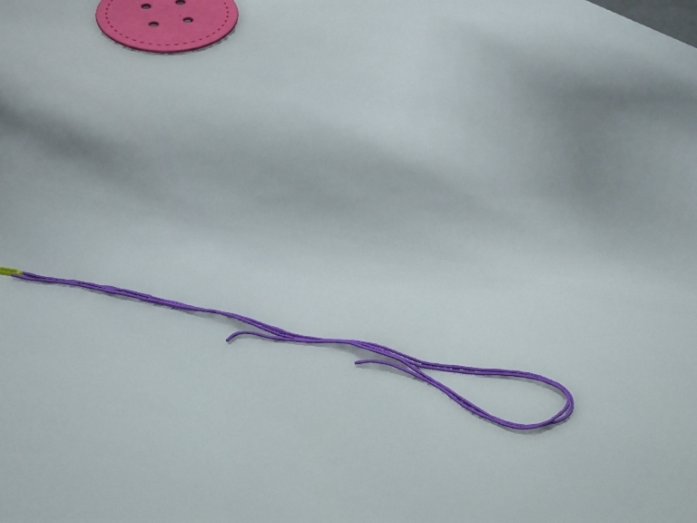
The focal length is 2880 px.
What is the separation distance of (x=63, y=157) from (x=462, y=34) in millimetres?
255

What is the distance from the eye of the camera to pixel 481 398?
138.0 centimetres

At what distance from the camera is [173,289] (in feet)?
4.743

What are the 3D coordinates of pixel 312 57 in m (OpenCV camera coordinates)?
(-0.020, -0.115, 1.625)

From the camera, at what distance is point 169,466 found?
1335 millimetres

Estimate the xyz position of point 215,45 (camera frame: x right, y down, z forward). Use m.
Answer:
(-0.075, -0.122, 1.633)

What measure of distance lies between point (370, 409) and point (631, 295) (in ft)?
0.531

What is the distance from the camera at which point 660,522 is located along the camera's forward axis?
4.297 ft

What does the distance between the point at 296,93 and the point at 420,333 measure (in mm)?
226

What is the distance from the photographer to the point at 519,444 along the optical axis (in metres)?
1.353

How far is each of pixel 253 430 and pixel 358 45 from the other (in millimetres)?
348

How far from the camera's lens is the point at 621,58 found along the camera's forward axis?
1.631 m

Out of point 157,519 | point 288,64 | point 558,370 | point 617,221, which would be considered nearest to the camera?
point 157,519

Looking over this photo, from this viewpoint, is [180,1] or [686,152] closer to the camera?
[686,152]

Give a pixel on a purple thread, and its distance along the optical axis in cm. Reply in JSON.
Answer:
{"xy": [320, 341], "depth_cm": 140.9}

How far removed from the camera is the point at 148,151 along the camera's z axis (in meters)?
1.545

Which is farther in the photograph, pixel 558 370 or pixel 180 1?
pixel 180 1

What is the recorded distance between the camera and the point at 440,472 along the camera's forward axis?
1.335 m
